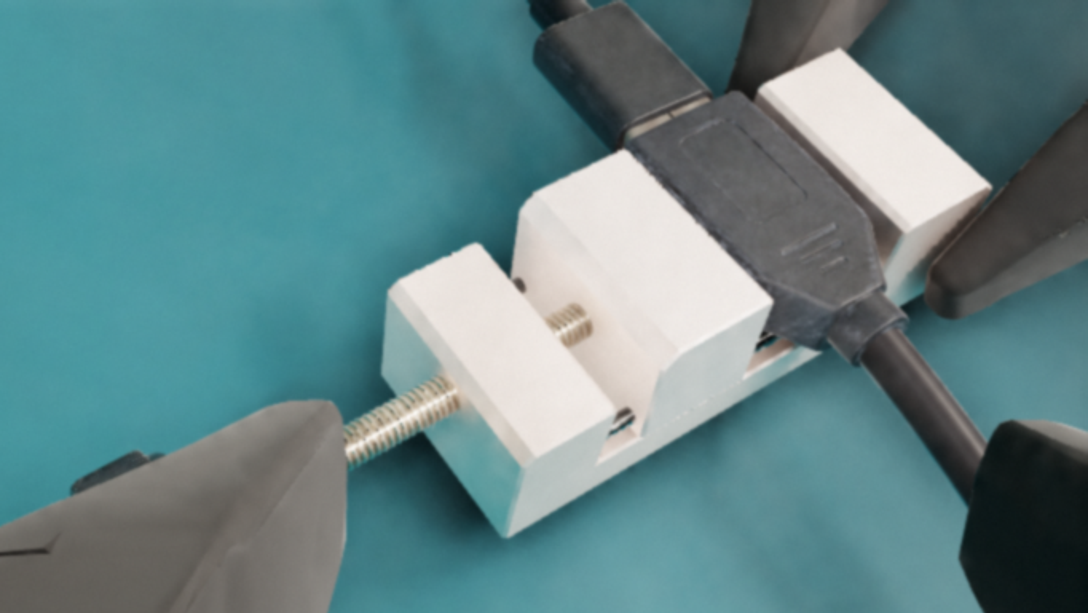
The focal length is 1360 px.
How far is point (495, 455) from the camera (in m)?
0.14
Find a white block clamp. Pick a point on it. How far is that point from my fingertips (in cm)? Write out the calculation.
Where the fingertips would meet: at (669, 472), depth ≈ 7.8 cm
White block clamp: at (629, 278), depth ≈ 13.9 cm
Ahead = object depth - fingertip depth = 13.9 - 7.8 = 6.1 cm
Right of the fingertips ≈ 0.5 cm
Down from the fingertips ≈ -1.4 cm
Straight-line distance = √(ahead² + right² + down²) = √(6.1² + 0.5² + (-1.4)²) = 6.3 cm
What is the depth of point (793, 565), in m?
0.15
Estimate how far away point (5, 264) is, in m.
0.17
